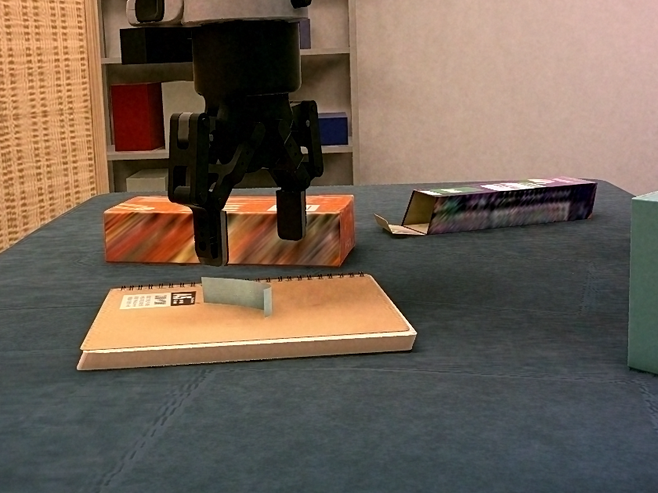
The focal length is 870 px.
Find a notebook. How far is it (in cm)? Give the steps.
Pixel: (132, 342)
Edges: (90, 329), (398, 310)
Span in pixels = sqrt((398 - 90)**2 + (329 - 310)**2) = 309 px
Physical span ~ 21.2 cm
Depth = focal length * physical span / span in pixels = 870 * 21.2 / 309 = 59.7 cm
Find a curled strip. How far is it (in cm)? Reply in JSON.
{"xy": [261, 299], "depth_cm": 61.7}
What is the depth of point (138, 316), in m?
0.615
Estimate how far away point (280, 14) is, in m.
0.567
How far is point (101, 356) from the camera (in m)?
0.545
